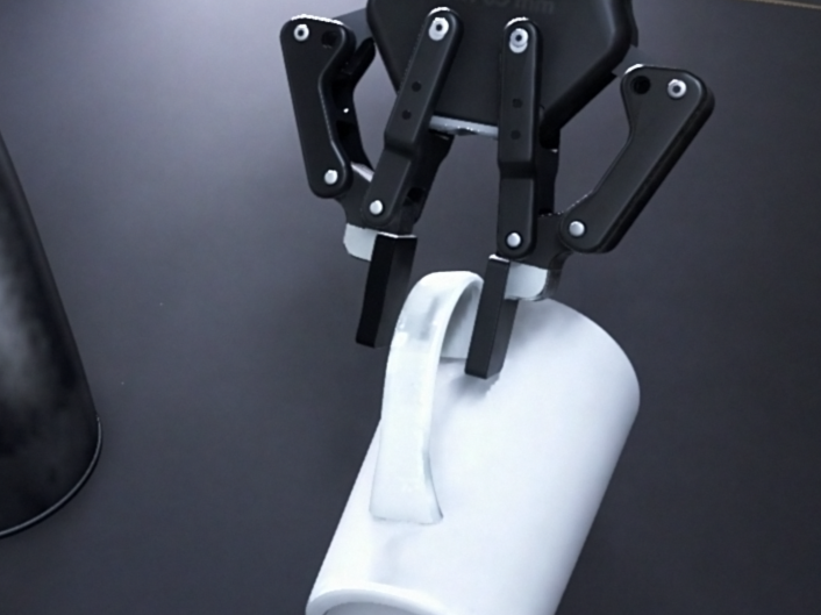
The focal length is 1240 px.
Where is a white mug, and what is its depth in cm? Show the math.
Position in the image: (409, 590)
Edges: (361, 467), (584, 540)
Apparent size = sqrt((584 - 361)^2 + (540 - 467)^2) = 235 px
Actual size: about 7.4 cm
Distance from the camera = focal length * actual size / apparent size = 1240 * 7.4 / 235 = 39.0 cm
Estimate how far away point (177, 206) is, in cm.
64.7
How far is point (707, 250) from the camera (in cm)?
56.4
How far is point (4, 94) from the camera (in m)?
0.765
